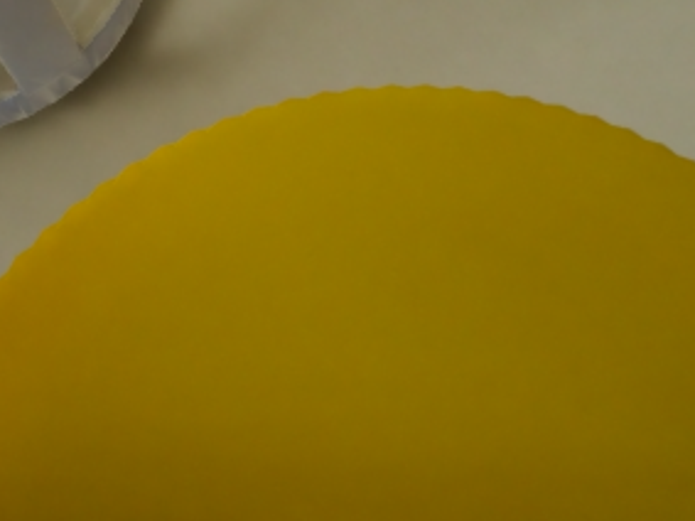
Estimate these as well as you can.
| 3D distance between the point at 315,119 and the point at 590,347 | 3.0 centimeters. |
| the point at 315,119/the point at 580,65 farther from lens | The point at 580,65. |
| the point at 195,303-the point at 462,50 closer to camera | The point at 195,303. |
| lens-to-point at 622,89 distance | 20.0 centimeters. |
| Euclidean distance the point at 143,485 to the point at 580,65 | 14.6 centimeters. |
